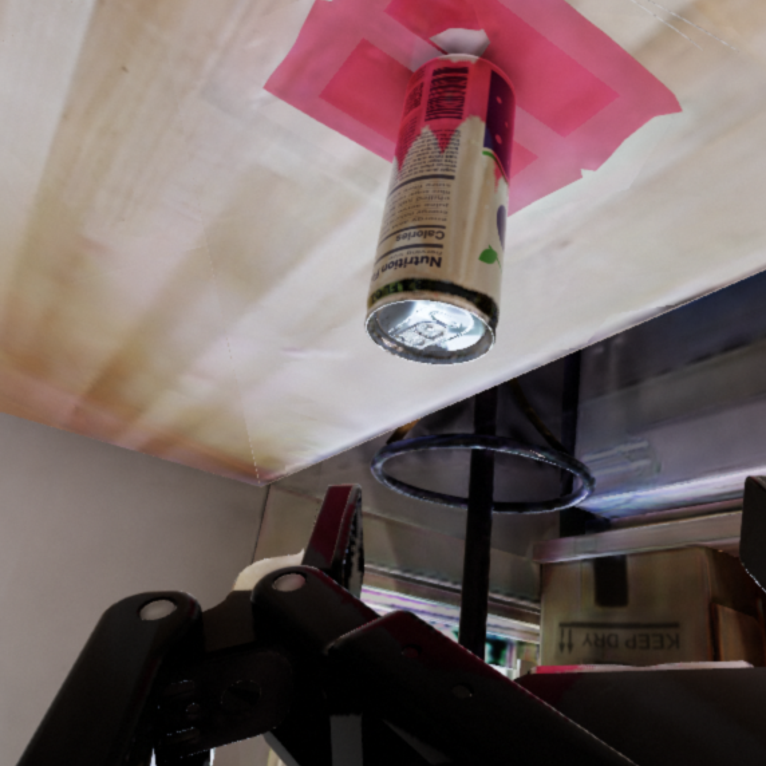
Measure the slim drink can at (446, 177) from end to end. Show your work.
True size ≈ 13.8 cm
Endpoints: (427, 364), (459, 53)
Apparent size = √((459 - 427)² + (364 - 53)²) = 313 px
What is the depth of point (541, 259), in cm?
44.7
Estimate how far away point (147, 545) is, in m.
0.926
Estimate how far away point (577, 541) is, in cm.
122.2
